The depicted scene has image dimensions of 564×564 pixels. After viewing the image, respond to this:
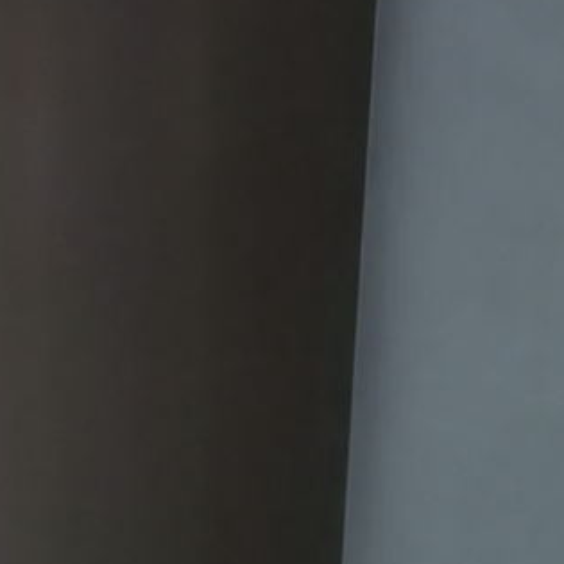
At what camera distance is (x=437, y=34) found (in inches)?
3.06

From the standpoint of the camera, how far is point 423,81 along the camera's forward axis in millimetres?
79

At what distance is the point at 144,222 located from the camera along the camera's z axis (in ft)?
0.20

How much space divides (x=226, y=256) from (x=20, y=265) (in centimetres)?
1.1

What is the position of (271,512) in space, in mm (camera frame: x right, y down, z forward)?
(-1, 13, 71)

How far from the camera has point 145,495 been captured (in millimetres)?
69

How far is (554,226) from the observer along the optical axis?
84 millimetres

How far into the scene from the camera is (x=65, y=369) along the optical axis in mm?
65

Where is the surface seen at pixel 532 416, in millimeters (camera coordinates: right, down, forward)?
(18, 10, 91)

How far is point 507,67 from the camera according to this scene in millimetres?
79

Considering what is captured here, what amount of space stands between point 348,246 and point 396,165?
1.8cm

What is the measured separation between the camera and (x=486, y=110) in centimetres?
8.0

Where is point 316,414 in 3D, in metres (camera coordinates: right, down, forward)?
(0.002, 0.007, 0.068)

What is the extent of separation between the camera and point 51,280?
6.3 cm
